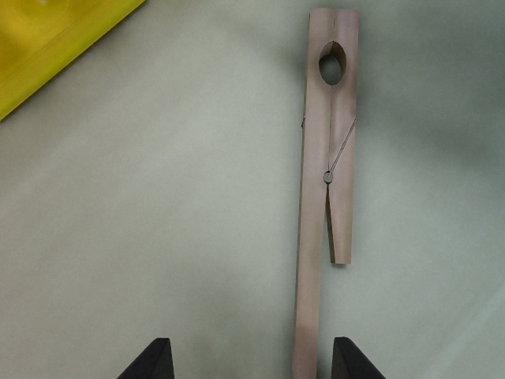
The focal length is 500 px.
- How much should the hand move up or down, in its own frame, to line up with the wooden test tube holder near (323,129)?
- up: 21 millimetres
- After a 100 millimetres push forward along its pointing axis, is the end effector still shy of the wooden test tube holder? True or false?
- false
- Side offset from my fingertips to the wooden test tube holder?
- right: 24 millimetres
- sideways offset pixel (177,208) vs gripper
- left: 28 millimetres
